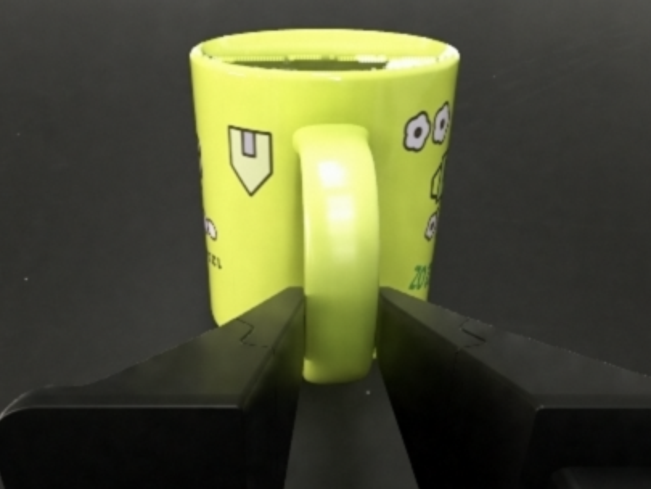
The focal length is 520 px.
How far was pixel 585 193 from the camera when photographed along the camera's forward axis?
0.281 meters

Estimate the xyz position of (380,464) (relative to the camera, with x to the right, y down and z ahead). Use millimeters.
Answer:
(18, 76, 180)

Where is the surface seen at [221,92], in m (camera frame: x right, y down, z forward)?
(-0.029, -0.041, 0.140)

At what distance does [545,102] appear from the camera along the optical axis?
1.118ft

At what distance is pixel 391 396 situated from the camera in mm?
112

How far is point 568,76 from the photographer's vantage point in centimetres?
36.4

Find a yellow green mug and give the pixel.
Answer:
(282, 209)

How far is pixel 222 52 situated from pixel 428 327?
0.395 ft

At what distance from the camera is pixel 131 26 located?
393mm

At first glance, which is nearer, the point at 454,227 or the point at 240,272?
the point at 240,272

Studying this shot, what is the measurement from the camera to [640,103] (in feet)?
1.127

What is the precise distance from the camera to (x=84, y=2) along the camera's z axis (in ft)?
1.374

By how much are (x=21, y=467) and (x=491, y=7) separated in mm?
469

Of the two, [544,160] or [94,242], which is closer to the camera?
[94,242]

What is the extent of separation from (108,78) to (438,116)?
0.273m

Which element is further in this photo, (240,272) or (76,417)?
(240,272)

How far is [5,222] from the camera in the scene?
248 millimetres

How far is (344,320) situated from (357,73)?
6.1 cm
